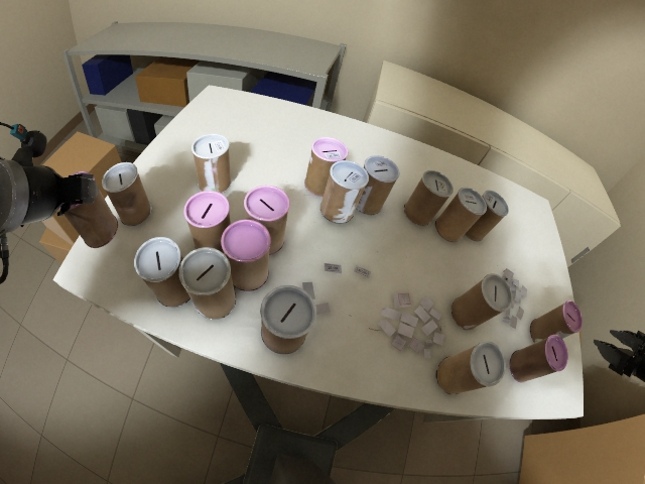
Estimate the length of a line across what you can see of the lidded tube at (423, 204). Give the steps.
True size ≈ 6.7 cm
Endpoints: (410, 195), (436, 213)
Size in the image = √((436 − 410)² + (213 − 195)²) = 32 px
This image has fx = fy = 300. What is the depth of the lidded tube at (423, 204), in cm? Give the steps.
Distance = focal length × true size / size in the image = 300 × 6.7 / 32 = 62.8 cm
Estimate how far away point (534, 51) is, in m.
0.941
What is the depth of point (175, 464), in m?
0.825
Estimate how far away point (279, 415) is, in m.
1.021
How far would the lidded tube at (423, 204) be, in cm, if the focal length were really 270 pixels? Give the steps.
Distance = focal length × true size / size in the image = 270 × 6.7 / 32 = 56.5 cm
